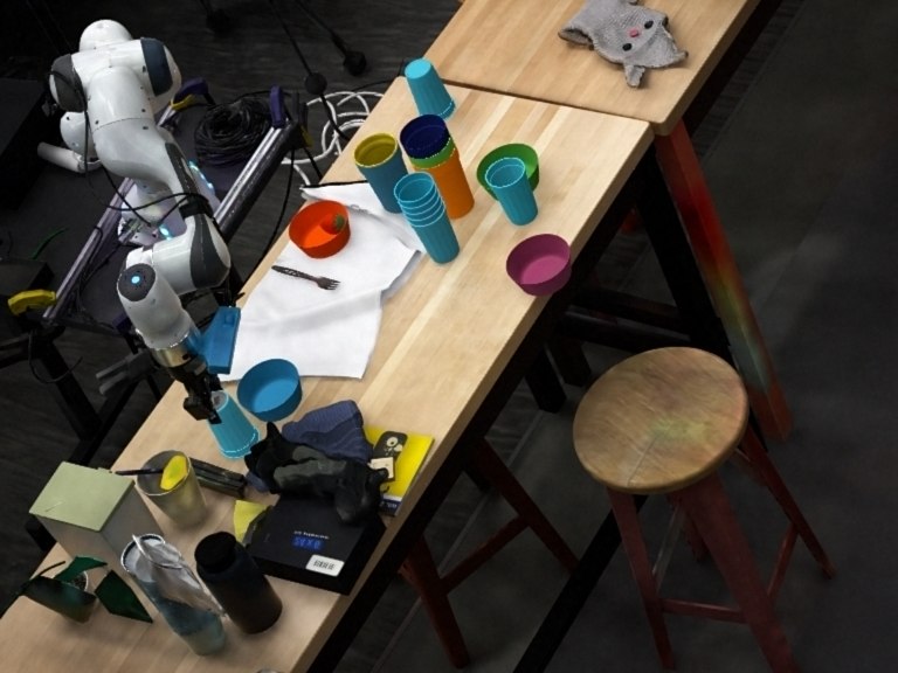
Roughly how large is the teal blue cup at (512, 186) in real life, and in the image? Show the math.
Real size ≈ 13.0 cm
Opposite edges: (499, 160), (530, 223)
Apparent size = √((530 − 499)² + (223 − 160)²) = 70 px
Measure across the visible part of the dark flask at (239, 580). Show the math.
Real size ≈ 8.6 cm
Opposite edges: (215, 598), (258, 567)
Apparent size = √((258 − 215)² + (598 − 567)²) = 53 px
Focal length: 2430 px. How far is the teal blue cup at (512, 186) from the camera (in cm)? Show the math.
Distance from the camera = focal length × real size ÷ apparent size = 2430 × 13.0 ÷ 70 = 451.3 cm
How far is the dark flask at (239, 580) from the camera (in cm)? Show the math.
Distance from the camera = focal length × real size ÷ apparent size = 2430 × 8.6 ÷ 53 = 394.3 cm
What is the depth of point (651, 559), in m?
5.136
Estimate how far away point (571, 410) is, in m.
5.474
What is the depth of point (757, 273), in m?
5.545
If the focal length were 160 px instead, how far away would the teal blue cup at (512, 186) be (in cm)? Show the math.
Distance from the camera = focal length × real size ÷ apparent size = 160 × 13.0 ÷ 70 = 29.7 cm
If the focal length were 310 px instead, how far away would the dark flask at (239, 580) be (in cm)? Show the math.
Distance from the camera = focal length × real size ÷ apparent size = 310 × 8.6 ÷ 53 = 50.3 cm
